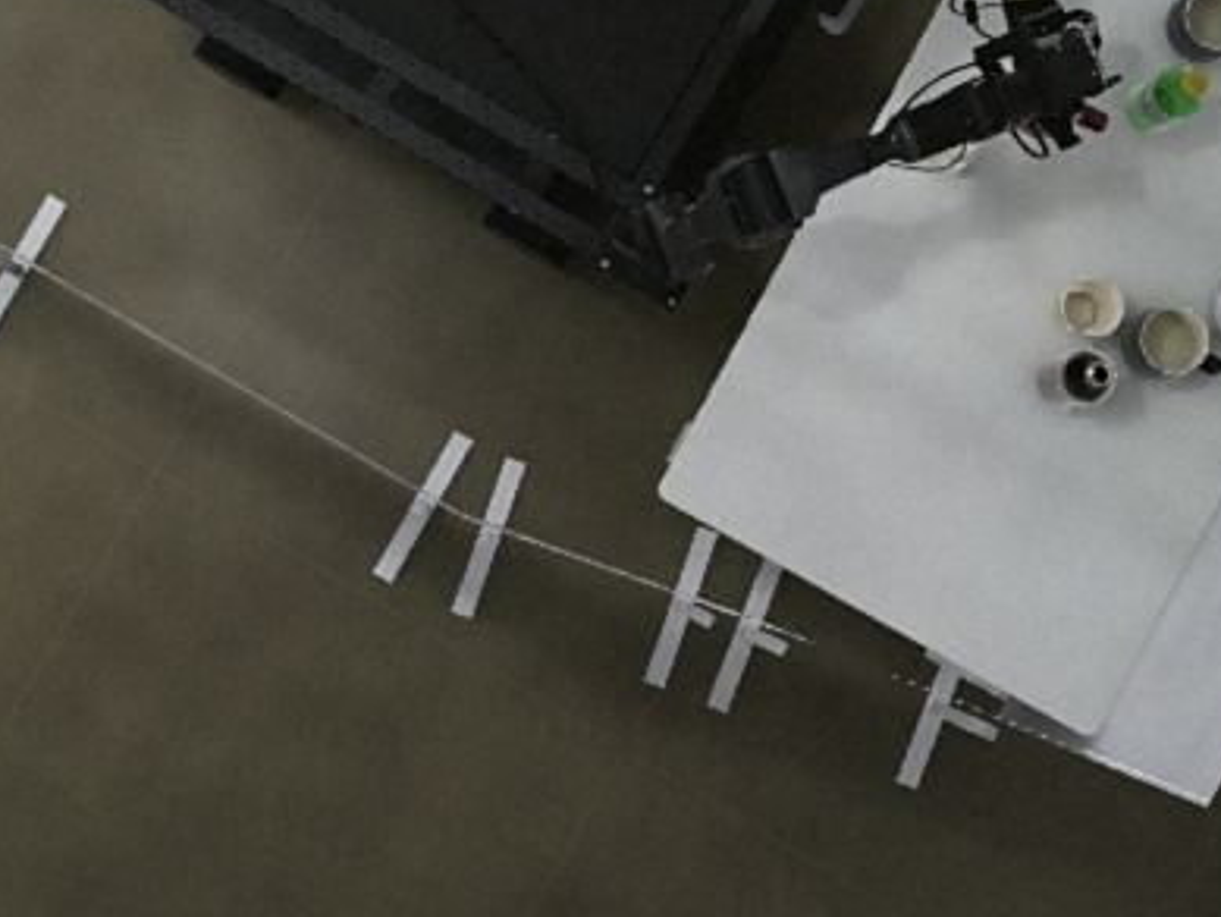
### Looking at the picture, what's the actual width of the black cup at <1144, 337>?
0.3 feet

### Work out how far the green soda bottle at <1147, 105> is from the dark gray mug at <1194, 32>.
0.6 feet

